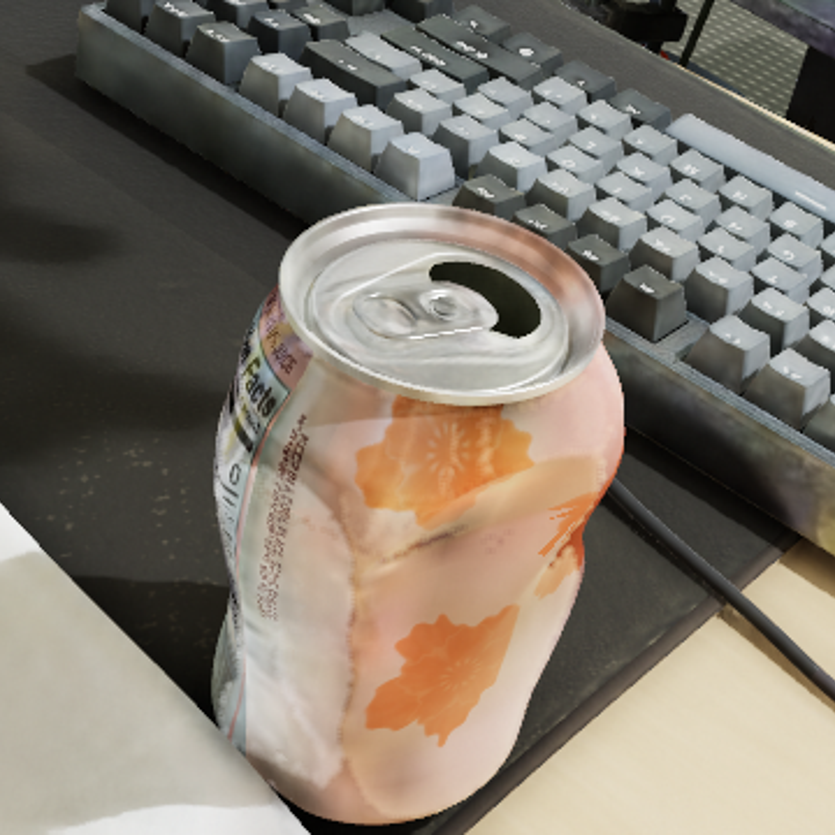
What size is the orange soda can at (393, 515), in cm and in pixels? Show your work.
Physical span ≈ 12.0 cm
Edges: (301, 806), (490, 216)
Apparent span = √((490 − 301)² + (806 − 216)²) = 620 px
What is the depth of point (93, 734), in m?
0.289
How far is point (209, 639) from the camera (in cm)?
32.3
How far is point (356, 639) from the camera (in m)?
0.247
